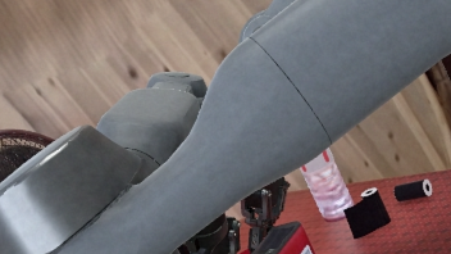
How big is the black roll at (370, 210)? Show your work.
Real size: about 6.8 cm
Edge pixels: (347, 221), (384, 204)
Apparent size = sqrt((384 - 347)^2 + (221 - 204)^2) = 41 px
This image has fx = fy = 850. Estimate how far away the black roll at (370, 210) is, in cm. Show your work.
Depth = focal length * real size / apparent size = 850 * 6.8 / 41 = 141.0 cm
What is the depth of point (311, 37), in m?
0.509
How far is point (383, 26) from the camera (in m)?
0.508
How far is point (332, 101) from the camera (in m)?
0.508
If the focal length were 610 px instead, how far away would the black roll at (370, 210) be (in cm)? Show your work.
Depth = focal length * real size / apparent size = 610 * 6.8 / 41 = 101.2 cm
